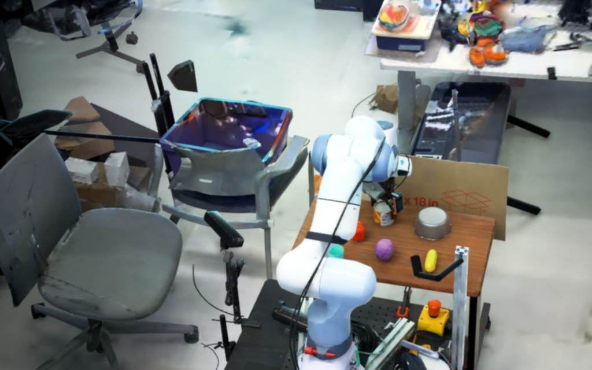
the spot at (210,126) distance from viewpoint ... 14 feet
the spot at (256,118) depth ... 14 feet
3D dist the grey cloth seen at (511,41) to the grey chair seen at (211,170) ... 5 feet
